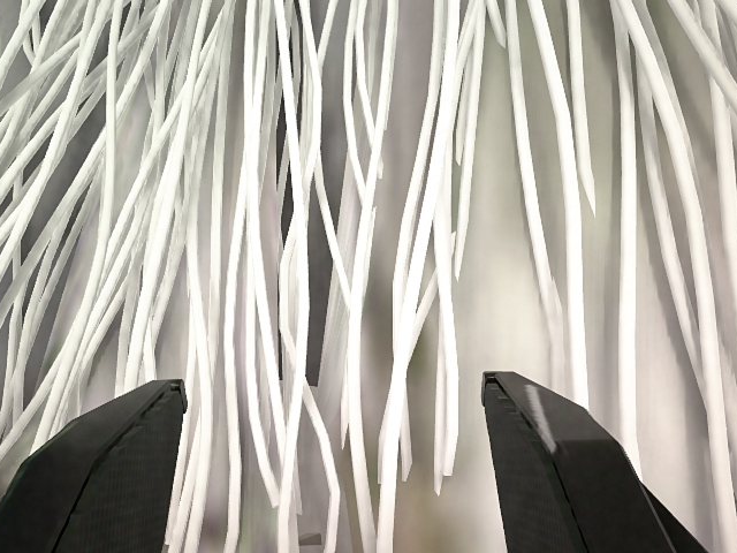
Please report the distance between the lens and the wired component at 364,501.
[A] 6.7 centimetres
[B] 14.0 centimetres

B

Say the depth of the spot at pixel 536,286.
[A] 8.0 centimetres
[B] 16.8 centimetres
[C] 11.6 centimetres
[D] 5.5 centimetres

B

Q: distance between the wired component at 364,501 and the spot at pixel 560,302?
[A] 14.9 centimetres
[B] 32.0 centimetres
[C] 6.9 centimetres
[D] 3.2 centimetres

C

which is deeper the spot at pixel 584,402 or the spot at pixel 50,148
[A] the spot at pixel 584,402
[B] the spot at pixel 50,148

B

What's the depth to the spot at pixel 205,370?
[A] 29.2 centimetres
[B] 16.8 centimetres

B

